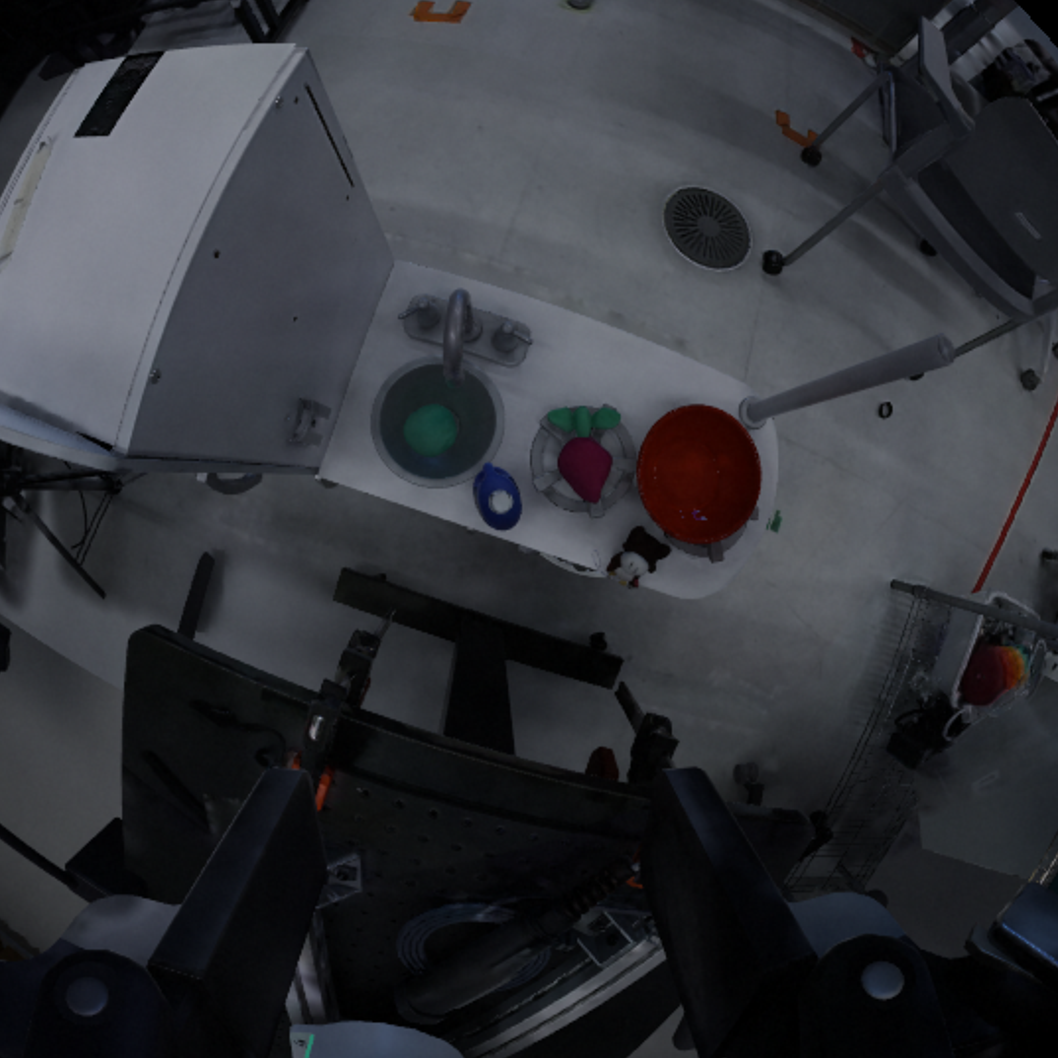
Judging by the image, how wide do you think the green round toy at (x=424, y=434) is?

69 mm.

